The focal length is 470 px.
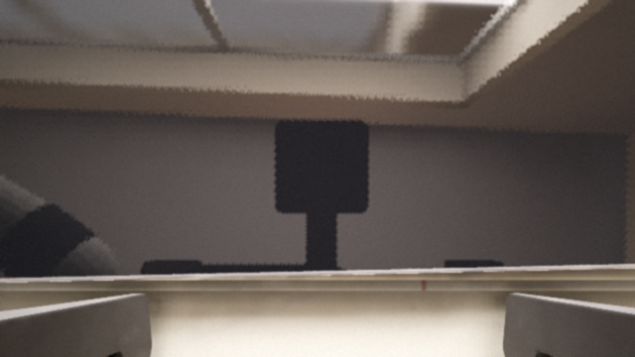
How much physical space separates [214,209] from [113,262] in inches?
0.93

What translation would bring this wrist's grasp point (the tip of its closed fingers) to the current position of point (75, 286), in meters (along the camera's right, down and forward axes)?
(-0.059, -0.007, 0.004)

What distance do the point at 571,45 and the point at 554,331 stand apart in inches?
2.44

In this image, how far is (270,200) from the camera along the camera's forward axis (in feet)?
0.324

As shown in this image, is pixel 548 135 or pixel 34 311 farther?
pixel 548 135

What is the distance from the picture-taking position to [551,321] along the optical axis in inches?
3.30

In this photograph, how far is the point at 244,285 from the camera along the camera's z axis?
4.28 inches

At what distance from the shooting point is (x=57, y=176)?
99 mm

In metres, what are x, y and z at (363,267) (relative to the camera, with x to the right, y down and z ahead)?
(0.010, 0.019, 0.097)

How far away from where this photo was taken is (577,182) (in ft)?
0.326

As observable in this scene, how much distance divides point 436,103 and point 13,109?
0.302ft

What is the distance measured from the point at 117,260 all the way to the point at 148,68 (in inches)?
1.64

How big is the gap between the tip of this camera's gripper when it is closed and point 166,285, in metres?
0.038

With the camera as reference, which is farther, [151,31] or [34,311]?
[151,31]

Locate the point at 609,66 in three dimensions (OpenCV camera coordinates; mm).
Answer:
(64, -25, 102)

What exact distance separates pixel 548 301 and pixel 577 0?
0.067 metres

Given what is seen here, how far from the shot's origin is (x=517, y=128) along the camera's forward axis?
0.331 feet

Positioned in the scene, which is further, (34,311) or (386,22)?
(386,22)

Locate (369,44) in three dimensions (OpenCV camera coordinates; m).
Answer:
(0.012, -0.030, 0.103)

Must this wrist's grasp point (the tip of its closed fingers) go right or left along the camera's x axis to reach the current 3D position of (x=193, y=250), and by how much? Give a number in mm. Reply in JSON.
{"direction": "left", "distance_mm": 28}

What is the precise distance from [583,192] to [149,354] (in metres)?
0.101

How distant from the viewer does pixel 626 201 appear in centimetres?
9.9

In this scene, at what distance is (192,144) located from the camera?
0.100 meters

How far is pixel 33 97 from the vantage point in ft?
0.333
